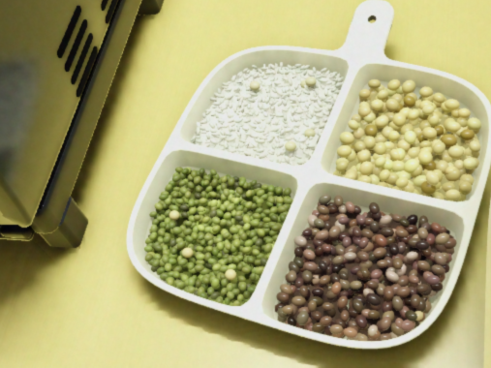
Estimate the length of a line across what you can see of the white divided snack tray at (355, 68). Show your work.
True size ≈ 16.6 cm
Edges: (181, 115), (477, 214)
Size in pixels = √((477 − 181)² + (214 − 115)²) = 312 px
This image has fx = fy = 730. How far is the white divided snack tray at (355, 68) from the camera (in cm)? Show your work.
Distance from the camera = focal length × true size / size in pixels = 730 × 16.6 / 312 = 38.8 cm
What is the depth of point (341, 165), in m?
0.37
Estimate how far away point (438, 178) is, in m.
0.35
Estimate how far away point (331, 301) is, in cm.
33.3
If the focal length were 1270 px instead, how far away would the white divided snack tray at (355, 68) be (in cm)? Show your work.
Distance from the camera = focal length × true size / size in pixels = 1270 × 16.6 / 312 = 67.6 cm
